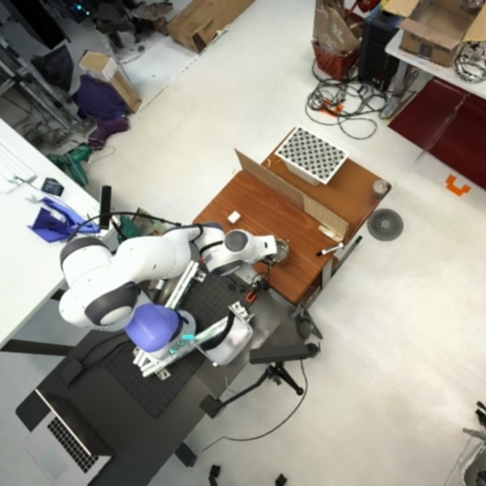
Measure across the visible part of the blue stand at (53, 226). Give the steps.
Actual size ≈ 17.0 cm
Opposite edges: (45, 241), (65, 206)
Size in the image = √((65 - 45)² + (241 - 206)²) = 40 px
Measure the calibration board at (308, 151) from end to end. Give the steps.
Actual size ≈ 30.3 cm
Opposite edges: (286, 138), (338, 169)
Size in the image = √((338 - 286)² + (169 - 138)²) = 61 px
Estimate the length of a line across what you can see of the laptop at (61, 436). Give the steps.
Actual size ≈ 22.7 cm
Opposite edges: (34, 460), (82, 419)
Size in the image = √((82 - 34)² + (460 - 419)²) = 63 px
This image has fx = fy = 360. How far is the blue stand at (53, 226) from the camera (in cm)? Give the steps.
Distance from the camera = focal length × actual size / size in the image = 360 × 17.0 / 40 = 153.0 cm
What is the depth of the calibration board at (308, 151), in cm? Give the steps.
Distance from the camera = focal length × actual size / size in the image = 360 × 30.3 / 61 = 178.8 cm
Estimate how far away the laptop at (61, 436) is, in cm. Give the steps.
Distance from the camera = focal length × actual size / size in the image = 360 × 22.7 / 63 = 129.7 cm
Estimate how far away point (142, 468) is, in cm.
134.7
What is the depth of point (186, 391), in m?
1.427
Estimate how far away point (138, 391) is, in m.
1.428
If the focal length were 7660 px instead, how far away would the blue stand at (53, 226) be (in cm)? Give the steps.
Distance from the camera = focal length × actual size / size in the image = 7660 × 17.0 / 40 = 3255.5 cm
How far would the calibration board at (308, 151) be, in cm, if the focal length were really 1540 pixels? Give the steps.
Distance from the camera = focal length × actual size / size in the image = 1540 × 30.3 / 61 = 765.0 cm
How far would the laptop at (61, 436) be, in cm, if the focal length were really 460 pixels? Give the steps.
Distance from the camera = focal length × actual size / size in the image = 460 × 22.7 / 63 = 165.7 cm
